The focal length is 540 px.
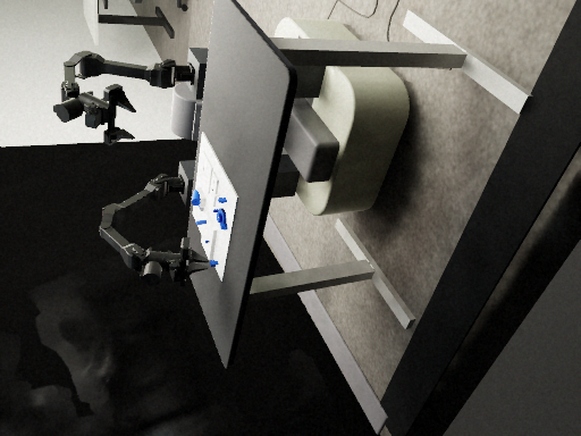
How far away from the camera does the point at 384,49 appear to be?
1680 mm

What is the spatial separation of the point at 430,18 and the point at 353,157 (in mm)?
580

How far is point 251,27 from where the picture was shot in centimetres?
145.0

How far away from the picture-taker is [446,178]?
2.01 meters

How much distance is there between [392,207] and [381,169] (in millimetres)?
186

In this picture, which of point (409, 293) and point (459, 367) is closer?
point (459, 367)

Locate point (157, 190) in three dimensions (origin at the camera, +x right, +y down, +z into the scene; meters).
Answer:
(-0.537, -0.112, 2.170)

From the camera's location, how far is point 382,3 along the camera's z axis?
2234mm

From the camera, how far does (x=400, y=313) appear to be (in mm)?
2310

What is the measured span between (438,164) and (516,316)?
0.62 m

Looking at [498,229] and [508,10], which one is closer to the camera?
[508,10]

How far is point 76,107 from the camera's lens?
1.61 metres

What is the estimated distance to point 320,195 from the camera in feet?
7.49

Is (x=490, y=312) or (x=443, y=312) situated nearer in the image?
(x=490, y=312)

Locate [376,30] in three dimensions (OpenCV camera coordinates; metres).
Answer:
(0.365, -0.800, 2.295)

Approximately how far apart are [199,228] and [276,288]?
414 millimetres

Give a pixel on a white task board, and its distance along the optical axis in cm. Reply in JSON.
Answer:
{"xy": [207, 185], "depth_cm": 191.8}

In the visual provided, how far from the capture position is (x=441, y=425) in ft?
7.17

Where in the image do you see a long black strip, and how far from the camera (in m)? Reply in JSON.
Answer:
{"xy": [488, 250], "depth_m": 1.841}
